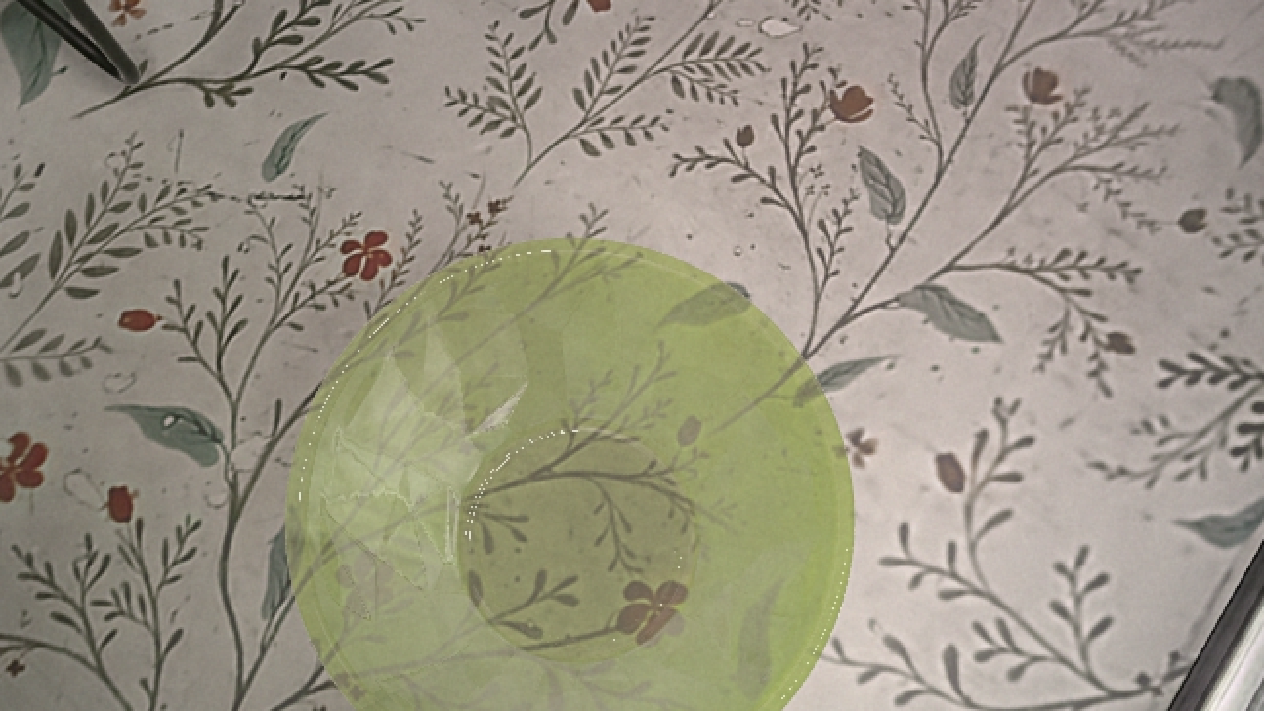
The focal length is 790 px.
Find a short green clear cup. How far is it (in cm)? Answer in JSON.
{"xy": [604, 588], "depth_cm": 19.7}
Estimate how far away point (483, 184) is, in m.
0.221
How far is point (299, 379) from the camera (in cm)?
21.1
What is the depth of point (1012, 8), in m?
0.234
